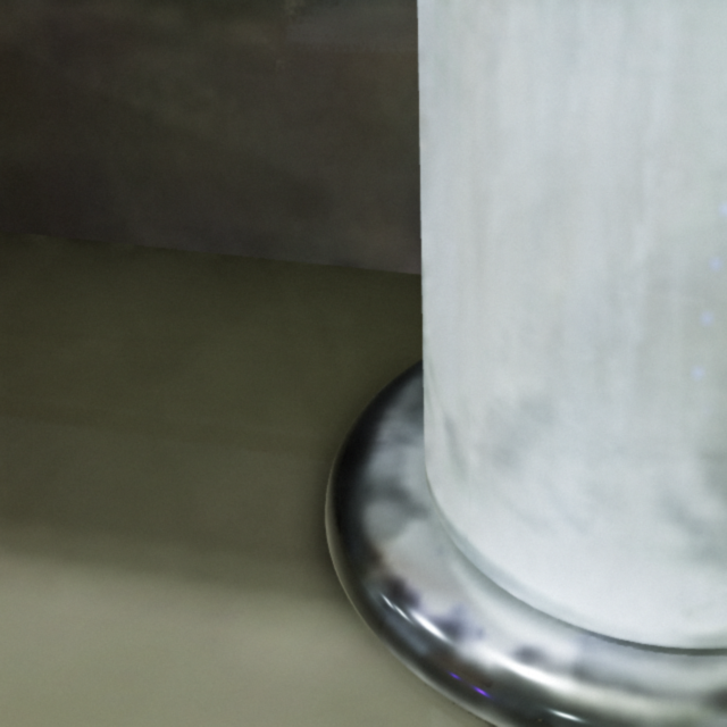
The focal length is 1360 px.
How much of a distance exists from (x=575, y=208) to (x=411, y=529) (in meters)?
0.133

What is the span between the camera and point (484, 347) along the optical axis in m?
0.296

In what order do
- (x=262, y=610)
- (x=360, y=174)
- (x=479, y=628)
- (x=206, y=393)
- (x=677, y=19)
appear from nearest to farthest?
(x=677, y=19) < (x=479, y=628) < (x=262, y=610) < (x=206, y=393) < (x=360, y=174)

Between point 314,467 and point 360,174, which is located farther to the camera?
point 360,174

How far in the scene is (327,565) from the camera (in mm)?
379

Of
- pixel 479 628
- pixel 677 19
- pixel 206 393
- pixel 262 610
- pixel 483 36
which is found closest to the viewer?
pixel 677 19

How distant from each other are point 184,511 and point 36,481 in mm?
48

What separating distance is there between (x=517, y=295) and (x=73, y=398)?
0.203m

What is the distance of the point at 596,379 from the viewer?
27.8 cm

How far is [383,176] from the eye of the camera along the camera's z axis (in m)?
0.464

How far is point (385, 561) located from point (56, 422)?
12.9cm

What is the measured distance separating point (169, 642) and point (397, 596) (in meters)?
0.062

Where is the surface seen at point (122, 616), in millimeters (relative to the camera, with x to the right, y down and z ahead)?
(-65, 68, 368)

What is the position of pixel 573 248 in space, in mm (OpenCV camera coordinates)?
(40, -22, 261)

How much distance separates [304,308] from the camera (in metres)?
0.467

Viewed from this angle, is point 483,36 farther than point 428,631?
No

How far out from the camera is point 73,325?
0.465 metres

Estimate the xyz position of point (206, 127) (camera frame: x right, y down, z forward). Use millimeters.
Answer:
(-54, -81, 471)

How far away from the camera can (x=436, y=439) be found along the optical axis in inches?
13.43

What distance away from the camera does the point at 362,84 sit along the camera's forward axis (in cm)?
45.0

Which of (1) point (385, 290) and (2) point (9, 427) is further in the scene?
(1) point (385, 290)

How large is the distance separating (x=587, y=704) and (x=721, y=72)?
0.533ft

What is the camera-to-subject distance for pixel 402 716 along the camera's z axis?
0.340 meters
